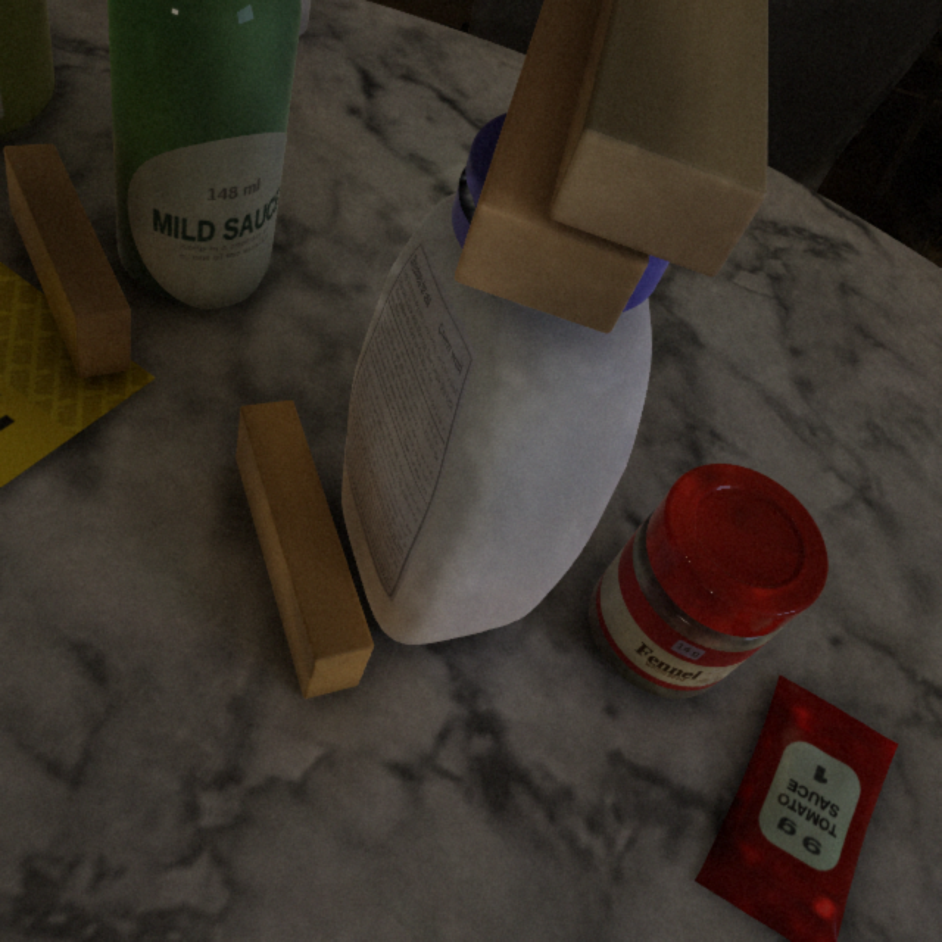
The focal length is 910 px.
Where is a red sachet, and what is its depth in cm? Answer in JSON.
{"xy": [810, 761], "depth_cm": 24.9}
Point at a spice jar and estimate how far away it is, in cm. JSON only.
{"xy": [710, 564], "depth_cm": 21.7}
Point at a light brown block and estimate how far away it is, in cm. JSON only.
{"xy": [624, 165], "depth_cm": 11.4}
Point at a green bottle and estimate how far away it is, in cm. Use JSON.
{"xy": [225, 171], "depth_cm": 25.3}
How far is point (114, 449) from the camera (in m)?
0.26
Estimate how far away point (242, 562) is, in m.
0.25
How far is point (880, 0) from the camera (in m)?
0.84
